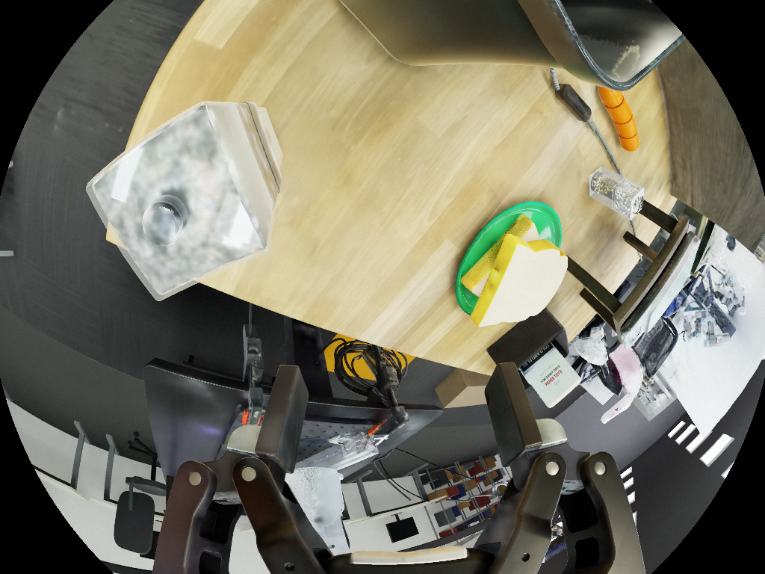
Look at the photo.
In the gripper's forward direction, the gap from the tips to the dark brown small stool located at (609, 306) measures fifteen centimetres.
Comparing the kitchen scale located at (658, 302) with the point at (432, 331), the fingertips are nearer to the point at (432, 331).
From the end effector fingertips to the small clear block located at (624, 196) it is thirty-six centimetres.
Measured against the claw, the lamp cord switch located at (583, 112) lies right.
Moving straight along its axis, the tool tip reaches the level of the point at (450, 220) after nineteen centimetres.
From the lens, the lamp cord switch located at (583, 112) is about twenty centimetres away.
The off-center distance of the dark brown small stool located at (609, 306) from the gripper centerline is thirty-one centimetres right.
